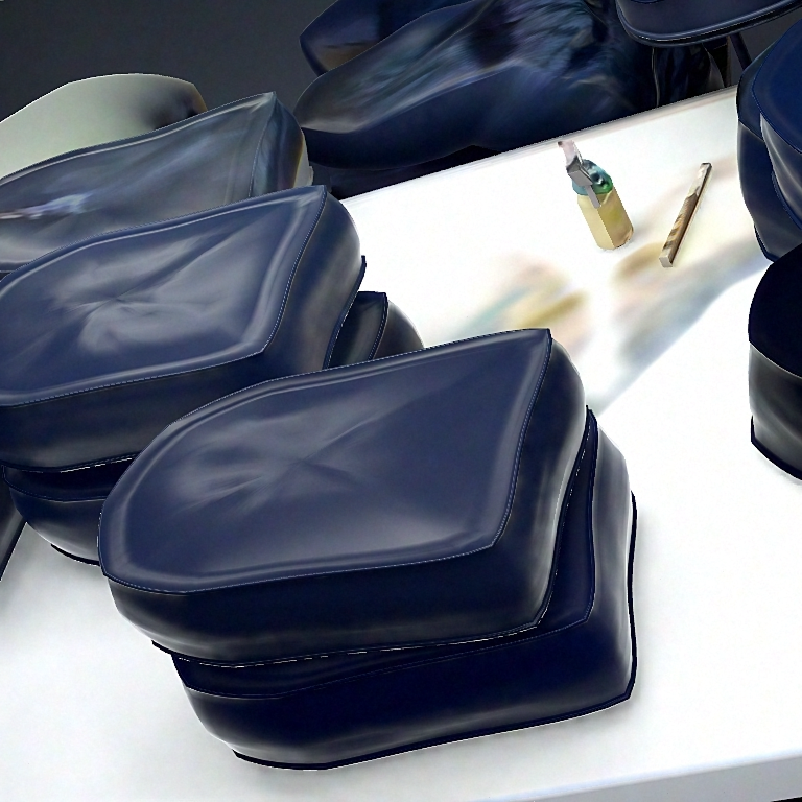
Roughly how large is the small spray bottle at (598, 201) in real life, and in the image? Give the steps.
Physical size ≈ 14.4 cm
Edge pixels: (571, 139), (619, 246)
Apparent size = √((619 - 571)² + (246 - 139)²) = 117 px
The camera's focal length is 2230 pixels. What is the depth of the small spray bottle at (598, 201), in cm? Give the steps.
Depth = focal length × physical size / apparent size = 2230 × 14.4 / 117 = 274.5 cm
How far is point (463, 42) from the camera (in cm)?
307.0
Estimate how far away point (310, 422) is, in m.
2.164
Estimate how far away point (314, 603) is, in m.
2.017
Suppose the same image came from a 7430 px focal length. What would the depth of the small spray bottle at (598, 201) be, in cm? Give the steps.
Depth = focal length × physical size / apparent size = 7430 × 14.4 / 117 = 914.5 cm
